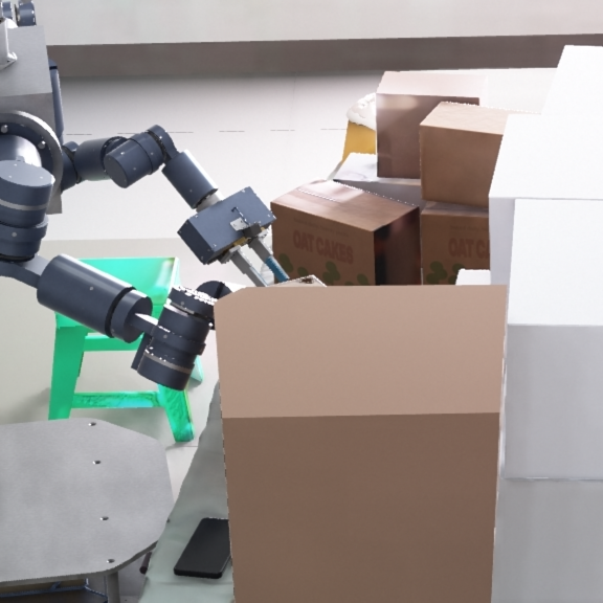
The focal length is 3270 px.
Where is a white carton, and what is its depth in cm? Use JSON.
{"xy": [584, 375], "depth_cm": 466.8}
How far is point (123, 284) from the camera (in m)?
4.71
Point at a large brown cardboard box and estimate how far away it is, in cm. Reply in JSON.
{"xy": [335, 506], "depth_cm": 437.4}
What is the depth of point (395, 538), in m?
4.40
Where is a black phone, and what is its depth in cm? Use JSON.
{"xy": [205, 561], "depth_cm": 497.8}
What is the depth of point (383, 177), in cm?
589.3
